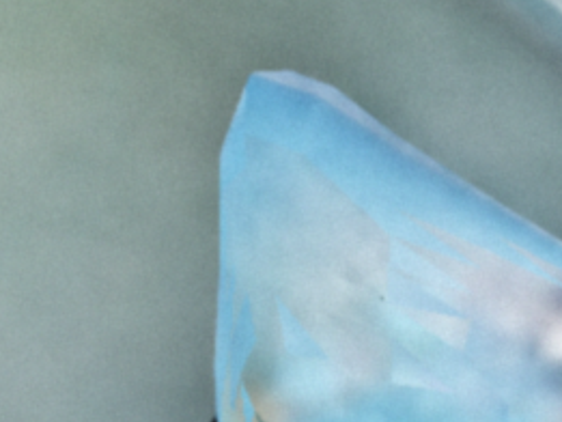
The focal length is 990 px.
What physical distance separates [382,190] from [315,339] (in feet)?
0.053

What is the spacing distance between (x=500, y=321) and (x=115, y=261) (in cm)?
7.9

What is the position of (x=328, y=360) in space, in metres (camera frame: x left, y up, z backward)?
(-0.004, -0.014, -0.092)

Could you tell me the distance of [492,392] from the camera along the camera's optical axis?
0.324 feet

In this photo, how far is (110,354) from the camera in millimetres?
162

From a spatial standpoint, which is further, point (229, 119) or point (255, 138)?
point (229, 119)

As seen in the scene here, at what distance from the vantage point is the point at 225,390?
98 mm

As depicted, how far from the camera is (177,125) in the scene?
16.0cm

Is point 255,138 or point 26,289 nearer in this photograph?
point 255,138

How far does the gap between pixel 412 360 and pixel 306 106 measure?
0.028m

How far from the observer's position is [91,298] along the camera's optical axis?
16.2 cm

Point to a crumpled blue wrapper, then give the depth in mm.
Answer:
[414,390], 94 mm

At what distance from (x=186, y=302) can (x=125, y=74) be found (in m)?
0.037

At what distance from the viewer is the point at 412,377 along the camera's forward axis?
0.094 metres

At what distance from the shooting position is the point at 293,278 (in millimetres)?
94

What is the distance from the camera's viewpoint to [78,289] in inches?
6.40

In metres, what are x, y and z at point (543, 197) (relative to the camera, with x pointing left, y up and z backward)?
(-0.041, 0.002, -0.152)
